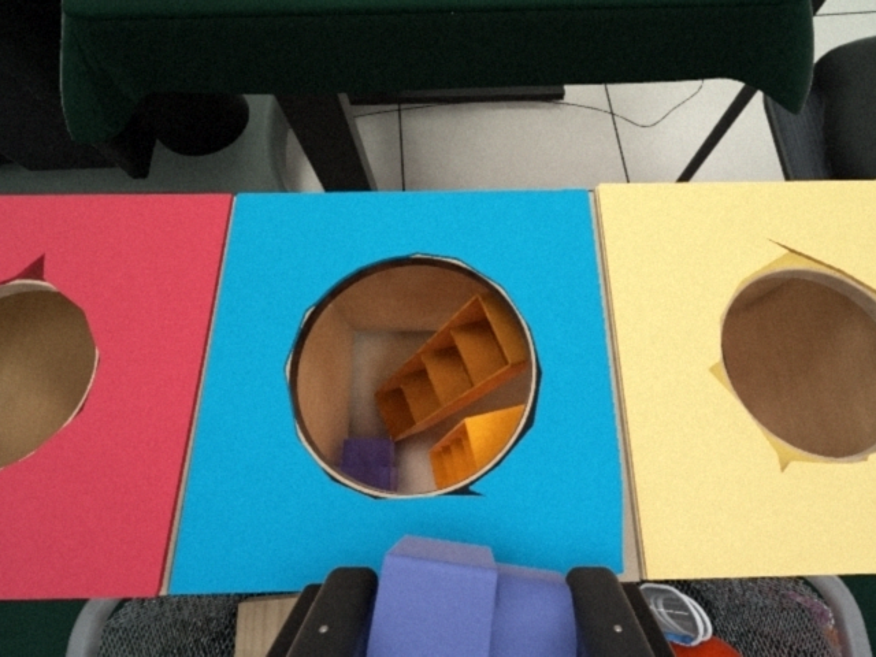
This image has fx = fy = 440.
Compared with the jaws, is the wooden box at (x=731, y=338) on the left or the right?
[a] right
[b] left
[a]

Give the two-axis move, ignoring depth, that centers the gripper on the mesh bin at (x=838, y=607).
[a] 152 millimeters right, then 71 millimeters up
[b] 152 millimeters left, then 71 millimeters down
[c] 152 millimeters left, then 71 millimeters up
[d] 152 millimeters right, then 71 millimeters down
[d]

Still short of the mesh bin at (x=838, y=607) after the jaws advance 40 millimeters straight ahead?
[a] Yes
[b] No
[a]

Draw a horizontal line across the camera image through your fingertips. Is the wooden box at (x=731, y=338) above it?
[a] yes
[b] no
[a]

